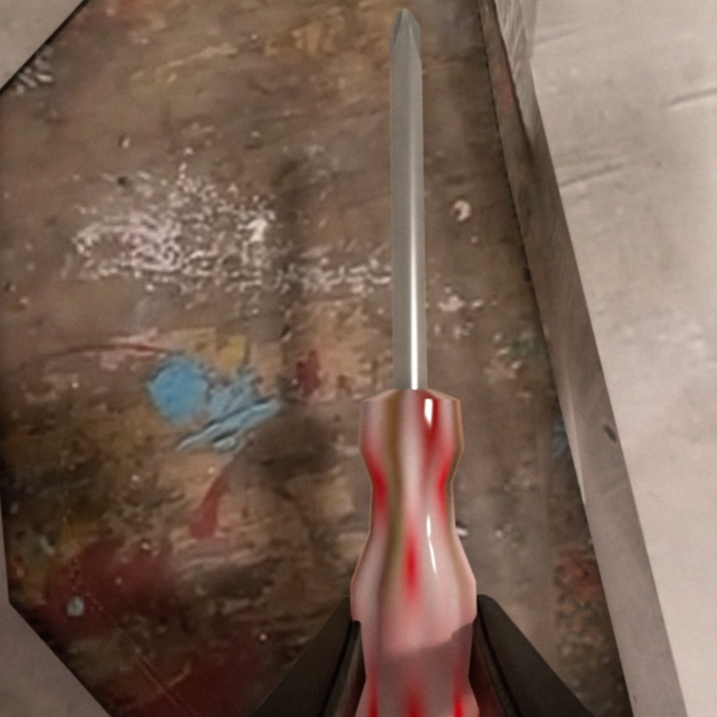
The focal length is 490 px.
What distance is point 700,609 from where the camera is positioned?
3.31 inches

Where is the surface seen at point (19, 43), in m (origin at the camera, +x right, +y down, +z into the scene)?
(-0.087, -0.082, 0.144)

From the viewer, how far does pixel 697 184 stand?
9.7cm

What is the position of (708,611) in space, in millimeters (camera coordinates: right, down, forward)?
(67, 48, 84)

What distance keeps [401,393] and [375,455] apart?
0.036ft

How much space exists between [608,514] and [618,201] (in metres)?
0.067

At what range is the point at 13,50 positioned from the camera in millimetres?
144

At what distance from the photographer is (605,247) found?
0.097 meters

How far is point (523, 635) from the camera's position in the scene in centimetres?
6.9

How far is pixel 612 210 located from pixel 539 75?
0.109 ft

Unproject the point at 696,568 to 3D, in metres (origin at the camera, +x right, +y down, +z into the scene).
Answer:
(0.065, 0.040, 0.085)

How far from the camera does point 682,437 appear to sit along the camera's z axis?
0.293 feet

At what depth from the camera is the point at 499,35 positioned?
0.406 ft

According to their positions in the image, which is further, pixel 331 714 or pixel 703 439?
pixel 703 439

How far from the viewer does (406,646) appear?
0.071 meters

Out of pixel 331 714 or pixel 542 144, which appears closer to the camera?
pixel 331 714

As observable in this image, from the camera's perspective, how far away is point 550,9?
106mm

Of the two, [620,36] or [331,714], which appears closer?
[331,714]

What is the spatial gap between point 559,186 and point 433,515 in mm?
72

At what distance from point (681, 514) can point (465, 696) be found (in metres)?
0.053

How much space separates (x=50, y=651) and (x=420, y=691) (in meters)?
0.099
